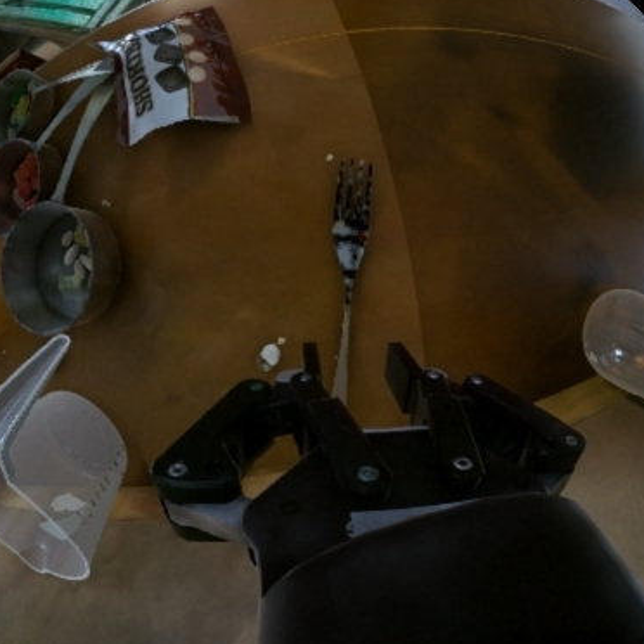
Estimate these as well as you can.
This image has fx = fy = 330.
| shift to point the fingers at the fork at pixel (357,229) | Right by 0.7 cm and up by 6.6 cm. |
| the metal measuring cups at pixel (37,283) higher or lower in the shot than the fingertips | Higher. |
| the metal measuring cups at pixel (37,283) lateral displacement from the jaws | Left by 22.6 cm. |
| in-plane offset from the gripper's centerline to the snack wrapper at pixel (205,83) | Left by 8.3 cm and up by 15.8 cm. |
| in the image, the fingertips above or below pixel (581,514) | Above. |
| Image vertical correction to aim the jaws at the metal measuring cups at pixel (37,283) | Up. |
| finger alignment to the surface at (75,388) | Left by 21.9 cm and down by 5.3 cm. |
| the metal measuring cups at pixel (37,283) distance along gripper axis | 3.6 cm. |
